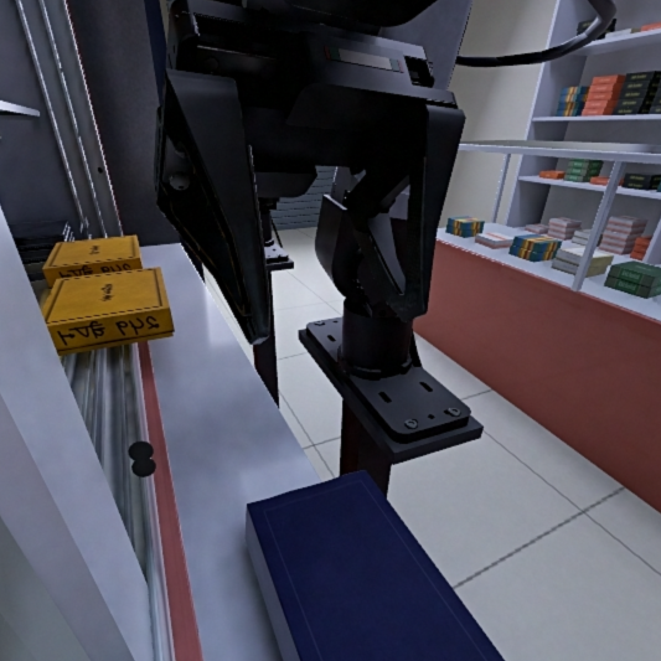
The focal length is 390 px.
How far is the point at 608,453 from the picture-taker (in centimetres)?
126.2

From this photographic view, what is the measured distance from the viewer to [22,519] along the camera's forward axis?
0.075m

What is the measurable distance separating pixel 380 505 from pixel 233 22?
22.3 centimetres

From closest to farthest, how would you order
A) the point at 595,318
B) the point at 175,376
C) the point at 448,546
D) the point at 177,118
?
the point at 177,118, the point at 175,376, the point at 448,546, the point at 595,318

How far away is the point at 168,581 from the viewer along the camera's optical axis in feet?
0.625

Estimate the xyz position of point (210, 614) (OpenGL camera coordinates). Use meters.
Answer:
(-0.060, -0.143, -0.184)

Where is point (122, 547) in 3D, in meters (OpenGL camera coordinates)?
(-0.072, -0.076, -0.127)

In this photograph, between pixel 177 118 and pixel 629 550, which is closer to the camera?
pixel 177 118

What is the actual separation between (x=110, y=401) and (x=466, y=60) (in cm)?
34.7

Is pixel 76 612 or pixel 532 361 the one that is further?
pixel 532 361

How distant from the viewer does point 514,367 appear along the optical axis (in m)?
1.560

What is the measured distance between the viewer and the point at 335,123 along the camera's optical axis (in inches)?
6.17

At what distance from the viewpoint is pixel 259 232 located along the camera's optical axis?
0.424 feet

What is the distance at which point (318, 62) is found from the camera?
0.137 m

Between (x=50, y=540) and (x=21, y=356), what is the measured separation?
1.60 inches

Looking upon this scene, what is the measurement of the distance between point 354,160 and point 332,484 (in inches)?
6.96

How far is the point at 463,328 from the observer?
70.59 inches
